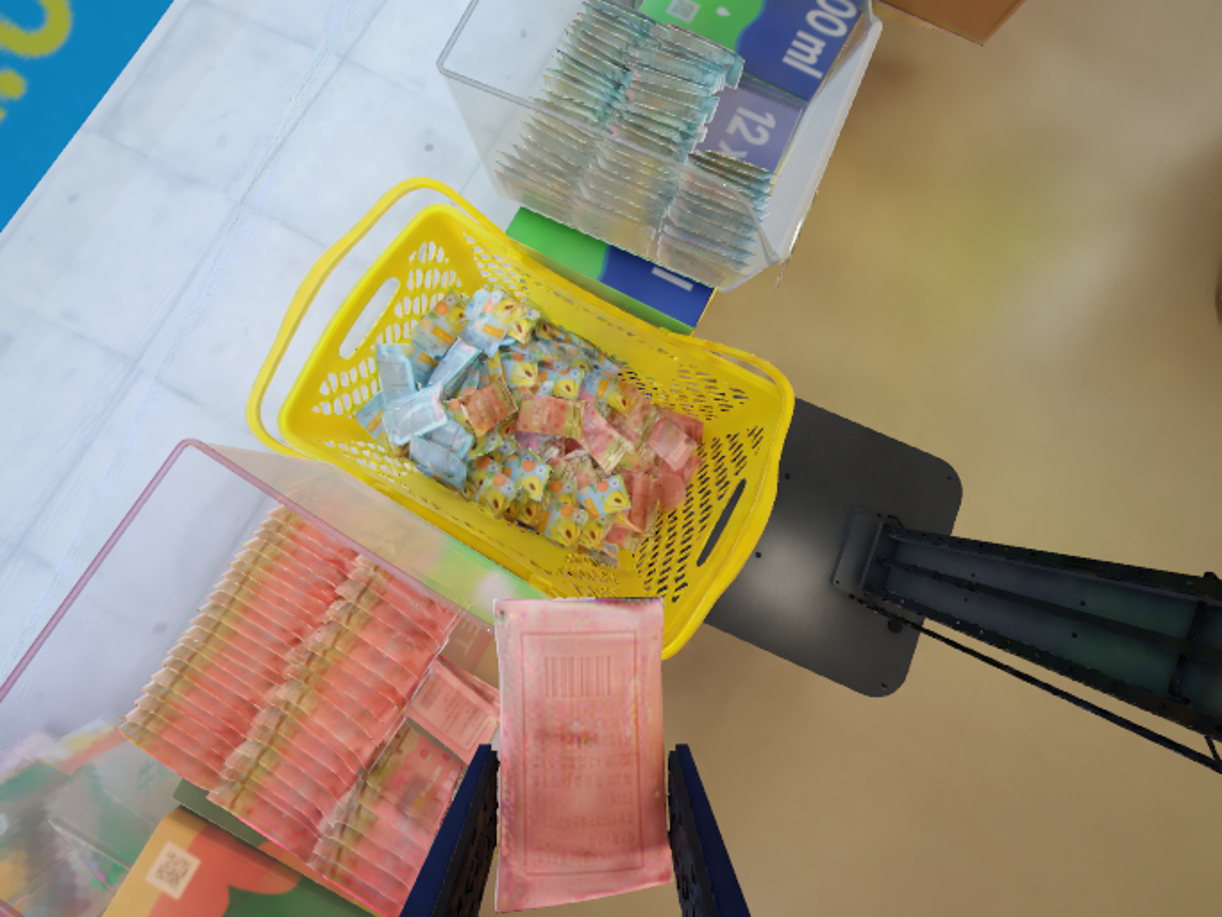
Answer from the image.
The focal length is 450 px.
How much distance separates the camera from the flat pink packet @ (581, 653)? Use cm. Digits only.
12.8

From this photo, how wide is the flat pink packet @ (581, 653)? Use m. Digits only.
0.046

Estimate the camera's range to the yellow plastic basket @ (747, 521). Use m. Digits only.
0.439

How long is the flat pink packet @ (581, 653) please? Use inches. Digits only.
3.1

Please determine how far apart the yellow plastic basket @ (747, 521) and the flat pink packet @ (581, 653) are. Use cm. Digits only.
34.7

